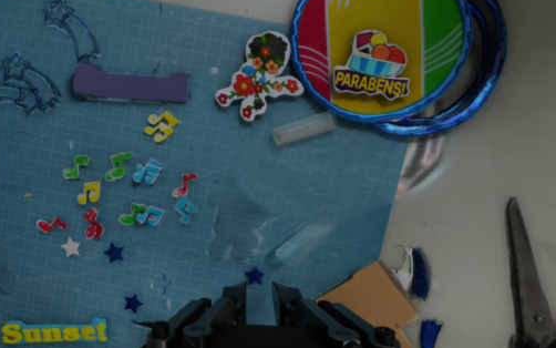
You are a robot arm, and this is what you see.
the blue foil rings near 412,132 camera distance: 25.3 cm
the colourful ice cream bowl cutout near 359,80 camera distance: 24.2 cm
the spot at pixel 193,330 camera distance: 11.5 cm
the spot at pixel 527,33 camera distance: 26.8 cm
the spot at pixel 330,292 camera distance: 24.6 cm
